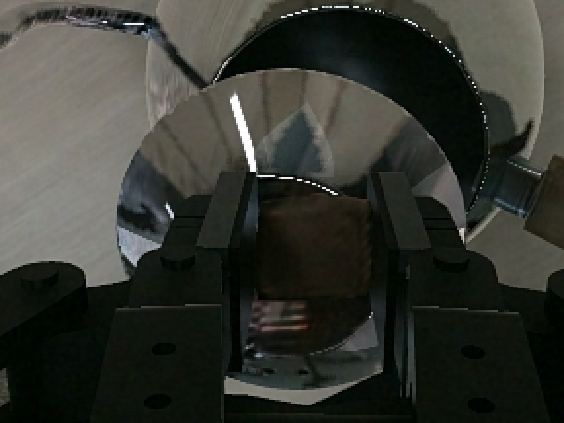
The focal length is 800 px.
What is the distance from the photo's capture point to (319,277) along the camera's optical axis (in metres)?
0.150

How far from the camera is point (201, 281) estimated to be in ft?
0.359

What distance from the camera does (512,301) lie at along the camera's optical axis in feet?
0.375

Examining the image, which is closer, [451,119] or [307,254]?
[307,254]

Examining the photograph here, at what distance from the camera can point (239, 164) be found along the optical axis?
16.4 centimetres

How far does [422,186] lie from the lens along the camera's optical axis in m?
0.169

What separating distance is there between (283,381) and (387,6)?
98 mm

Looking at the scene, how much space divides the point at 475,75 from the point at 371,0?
0.111 ft

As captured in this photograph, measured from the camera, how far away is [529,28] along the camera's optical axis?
0.807 ft

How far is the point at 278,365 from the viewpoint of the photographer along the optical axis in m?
0.183

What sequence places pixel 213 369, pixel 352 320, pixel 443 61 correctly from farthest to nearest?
pixel 443 61 > pixel 352 320 > pixel 213 369

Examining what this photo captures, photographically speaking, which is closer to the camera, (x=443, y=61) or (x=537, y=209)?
(x=537, y=209)

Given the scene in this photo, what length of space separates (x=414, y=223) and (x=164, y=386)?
6.2 centimetres

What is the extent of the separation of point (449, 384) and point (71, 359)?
0.175 feet

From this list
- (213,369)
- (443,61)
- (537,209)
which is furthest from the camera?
(443,61)

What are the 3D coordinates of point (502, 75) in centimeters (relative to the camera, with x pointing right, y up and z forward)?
(6.1, 3.8, 22.2)

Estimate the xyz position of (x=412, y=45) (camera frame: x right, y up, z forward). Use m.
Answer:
(0.055, 0.069, 0.332)

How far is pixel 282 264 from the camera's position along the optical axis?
150mm

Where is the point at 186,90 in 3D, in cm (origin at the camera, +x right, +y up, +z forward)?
(-2.7, 3.4, 22.7)

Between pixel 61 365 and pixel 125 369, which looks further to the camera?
pixel 61 365

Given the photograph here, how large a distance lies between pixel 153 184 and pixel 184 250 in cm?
6.1

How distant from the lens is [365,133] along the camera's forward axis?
0.540 feet

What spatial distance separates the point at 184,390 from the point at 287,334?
9.8 centimetres
